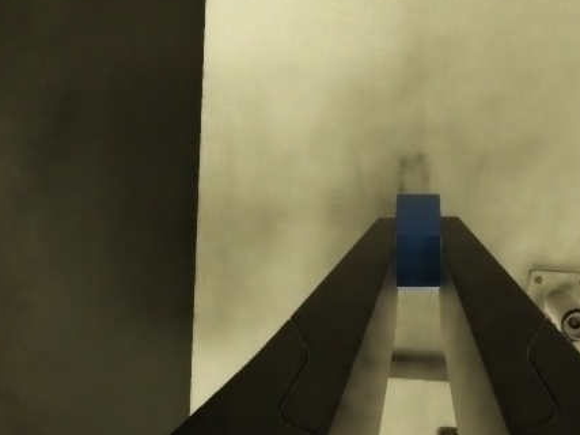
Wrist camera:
distance camera the spot at (x=334, y=80)
=> 118 mm
Let me know whether the spot at (x=529, y=271) is farther from the camera than 200 mm.
=> Nope
How far away from the viewer does the spot at (x=341, y=279) sit?
=> 70 mm
